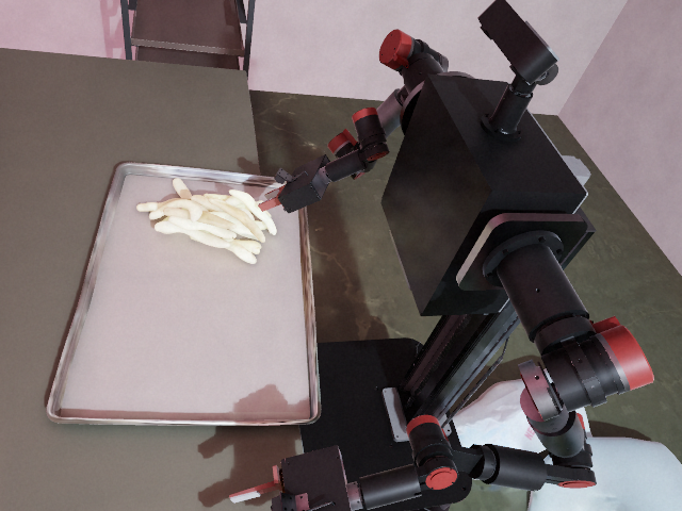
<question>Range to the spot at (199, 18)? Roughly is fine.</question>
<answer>about 242 cm</answer>
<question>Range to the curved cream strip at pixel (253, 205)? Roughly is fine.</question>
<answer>about 123 cm</answer>
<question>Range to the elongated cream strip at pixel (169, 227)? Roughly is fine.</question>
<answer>about 116 cm</answer>
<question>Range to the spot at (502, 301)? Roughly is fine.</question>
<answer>about 93 cm</answer>
